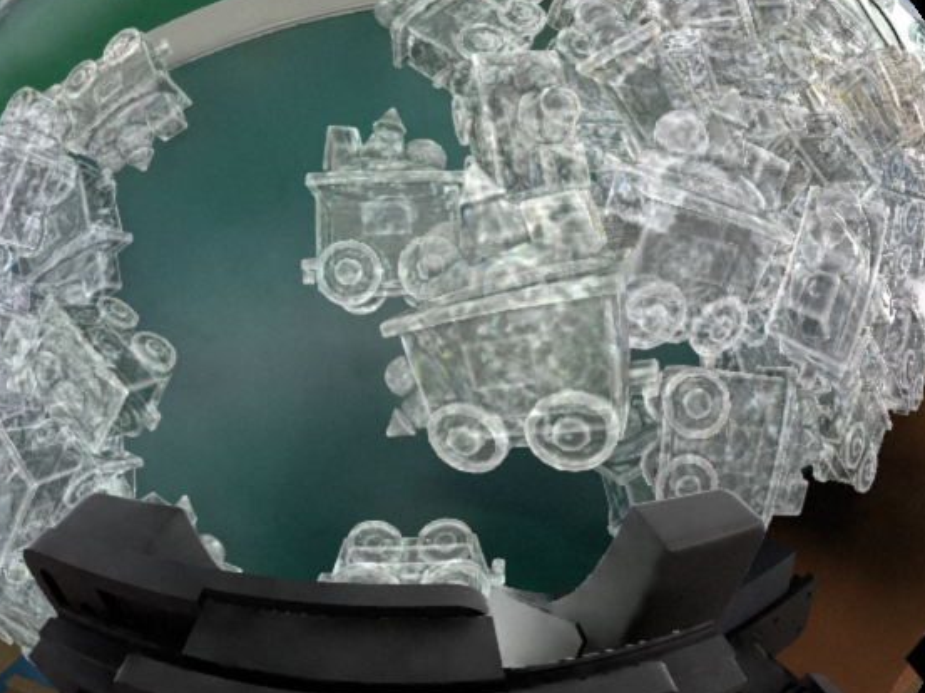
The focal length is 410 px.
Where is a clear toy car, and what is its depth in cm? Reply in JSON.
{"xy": [490, 340], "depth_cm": 9.3}
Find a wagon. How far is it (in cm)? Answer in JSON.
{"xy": [66, 352], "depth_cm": 10.2}
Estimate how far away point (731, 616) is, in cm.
18.0
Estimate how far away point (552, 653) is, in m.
0.066
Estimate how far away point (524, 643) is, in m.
0.084
